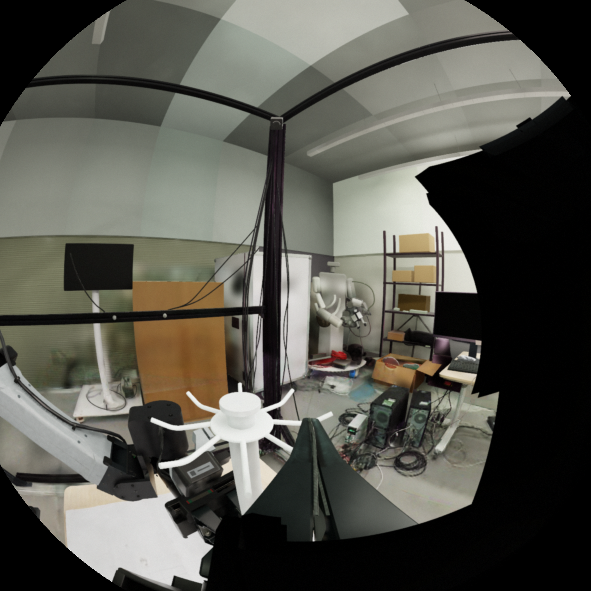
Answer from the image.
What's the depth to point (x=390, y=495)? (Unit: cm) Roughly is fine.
89 cm
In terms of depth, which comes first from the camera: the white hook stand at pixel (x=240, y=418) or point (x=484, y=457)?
the white hook stand at pixel (x=240, y=418)
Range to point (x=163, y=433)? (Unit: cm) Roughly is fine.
20 cm
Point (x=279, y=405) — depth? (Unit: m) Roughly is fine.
0.16 m
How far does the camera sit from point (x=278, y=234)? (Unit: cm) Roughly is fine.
133 cm
